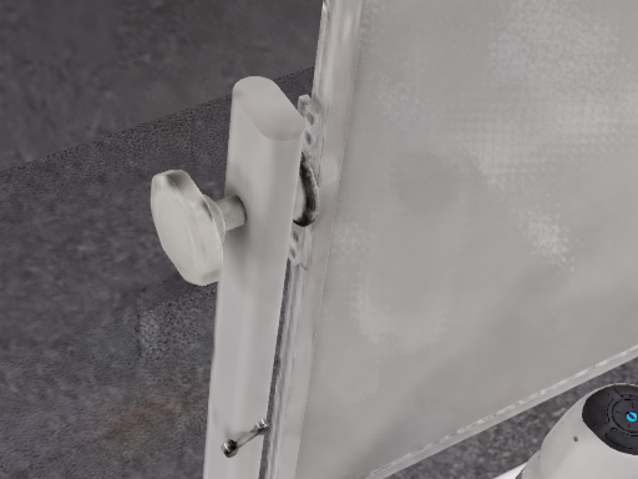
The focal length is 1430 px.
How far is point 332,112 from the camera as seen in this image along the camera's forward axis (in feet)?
2.98

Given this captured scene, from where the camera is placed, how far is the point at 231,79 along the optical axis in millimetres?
3110

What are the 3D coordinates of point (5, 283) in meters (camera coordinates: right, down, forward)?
(-0.592, 0.084, 2.689)

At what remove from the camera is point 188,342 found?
2.64 metres

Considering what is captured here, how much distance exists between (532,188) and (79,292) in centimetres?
169.4

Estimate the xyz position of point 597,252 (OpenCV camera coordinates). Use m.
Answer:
(0.244, 0.011, 1.262)

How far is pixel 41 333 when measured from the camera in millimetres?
2623

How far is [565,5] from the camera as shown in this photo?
970 mm

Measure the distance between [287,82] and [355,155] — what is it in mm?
2179

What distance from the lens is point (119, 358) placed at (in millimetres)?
2604

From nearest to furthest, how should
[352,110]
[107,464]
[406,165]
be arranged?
[352,110], [406,165], [107,464]

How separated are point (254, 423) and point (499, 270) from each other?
0.799 feet

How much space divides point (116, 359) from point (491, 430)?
0.69 m

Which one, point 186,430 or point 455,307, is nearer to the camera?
point 455,307

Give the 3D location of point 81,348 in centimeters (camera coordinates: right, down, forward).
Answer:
(-43.4, 19.9, 261.0)

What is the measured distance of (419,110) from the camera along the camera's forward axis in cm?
96.5

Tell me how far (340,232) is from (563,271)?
0.31m

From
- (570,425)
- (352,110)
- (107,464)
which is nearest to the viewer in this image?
(352,110)

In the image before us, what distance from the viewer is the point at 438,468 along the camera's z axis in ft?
8.27

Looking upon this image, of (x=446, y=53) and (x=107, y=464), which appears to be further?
(x=107, y=464)

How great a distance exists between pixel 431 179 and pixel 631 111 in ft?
0.63

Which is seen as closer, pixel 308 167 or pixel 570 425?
pixel 308 167

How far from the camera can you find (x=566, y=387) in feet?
4.68
